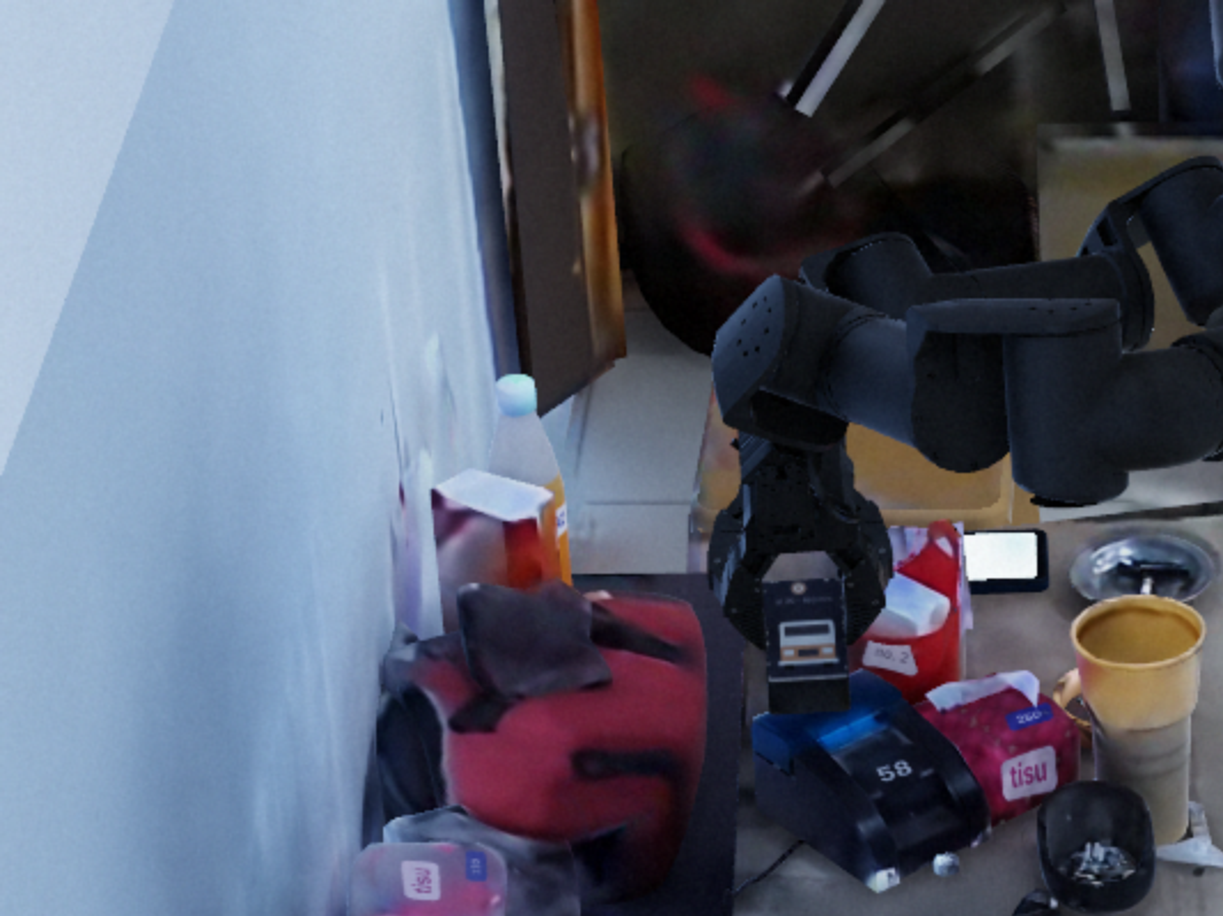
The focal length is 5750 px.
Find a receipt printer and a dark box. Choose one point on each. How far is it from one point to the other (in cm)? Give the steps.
Receipt printer: at (859, 770), depth: about 423.7 cm
Dark box: at (818, 696), depth: about 417.9 cm
Offset in the image plane: about 6.5 cm
Depth offset = 423.7 - 417.9 = 5.8 cm
Total distance = sqrt(offset in the image plane^2 + depth offset^2) = sqrt(6.5^2 + 5.8^2) = 8.7 cm
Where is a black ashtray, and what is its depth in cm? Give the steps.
Location: (1120, 841)
Edge pixels: (1037, 848), (1155, 848)
Size in pixels = 1155 - 1037 = 118 px
Physical size: about 8.8 cm
Depth = focal length * physical size / size in pixels = 5750 * 8.8 / 118 = 428.8 cm
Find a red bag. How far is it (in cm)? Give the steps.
Location: (551, 673)
Edge pixels: (376, 710), (701, 763)
Size in pixels = sqrt((701 - 376)^2 + (763 - 710)^2) = 329 px
Physical size: about 28.9 cm
Depth = focal length * physical size / size in pixels = 5750 * 28.9 / 329 = 505.1 cm
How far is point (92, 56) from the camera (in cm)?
369.2
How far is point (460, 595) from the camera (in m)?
4.816
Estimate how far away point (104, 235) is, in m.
3.721
